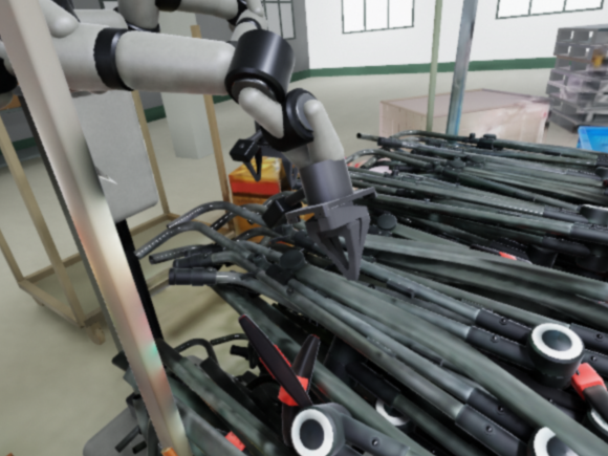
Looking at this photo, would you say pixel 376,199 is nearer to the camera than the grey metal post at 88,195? nope
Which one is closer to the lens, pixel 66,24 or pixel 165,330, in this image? pixel 66,24
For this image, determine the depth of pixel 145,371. 426 mm
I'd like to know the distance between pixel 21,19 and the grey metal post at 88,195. 134 mm
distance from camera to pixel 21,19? 270 mm
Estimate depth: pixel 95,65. 406 mm
